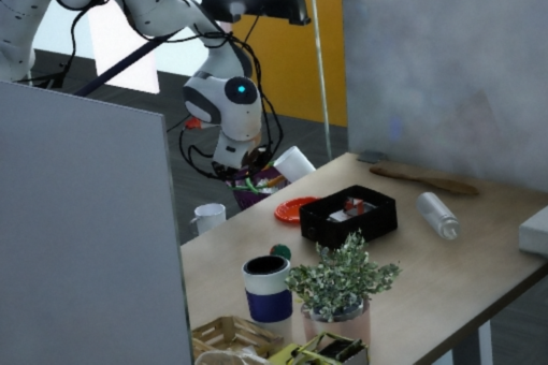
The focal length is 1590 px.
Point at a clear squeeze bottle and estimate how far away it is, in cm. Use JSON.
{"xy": [426, 206], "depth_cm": 338.4}
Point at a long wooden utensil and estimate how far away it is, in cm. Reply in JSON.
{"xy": [465, 191], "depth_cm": 352.5}
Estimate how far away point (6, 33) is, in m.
3.283
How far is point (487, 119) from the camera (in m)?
3.574
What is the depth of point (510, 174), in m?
3.575
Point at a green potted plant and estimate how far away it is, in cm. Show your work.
Location: (349, 292)
Endpoints: (308, 312), (366, 252)
Size in the image = √((366 - 308)² + (312 - 252)²) = 83 px
Real size ≈ 14.7 cm
Depth = focal length × real size / size in the image = 1590 × 14.7 / 83 = 281.6 cm
